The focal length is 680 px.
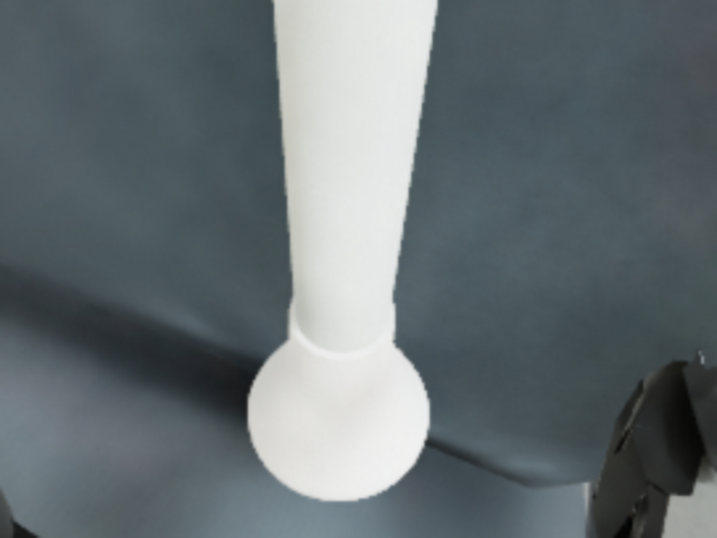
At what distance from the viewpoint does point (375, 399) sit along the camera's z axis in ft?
0.681

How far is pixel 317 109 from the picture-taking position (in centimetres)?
12.0

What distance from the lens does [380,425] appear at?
0.705 ft

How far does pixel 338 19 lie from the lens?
0.105 meters

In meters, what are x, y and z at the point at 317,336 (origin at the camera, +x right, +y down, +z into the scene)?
(-0.012, 0.019, 0.182)

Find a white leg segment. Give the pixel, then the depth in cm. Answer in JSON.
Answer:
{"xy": [362, 410], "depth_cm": 20.7}

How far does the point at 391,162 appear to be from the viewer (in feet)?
0.433

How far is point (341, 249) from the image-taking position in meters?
0.149

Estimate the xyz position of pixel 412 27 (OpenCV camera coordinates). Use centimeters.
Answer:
(0.8, -3.7, 11.1)

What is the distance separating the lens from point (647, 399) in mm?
110

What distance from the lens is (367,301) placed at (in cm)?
16.8
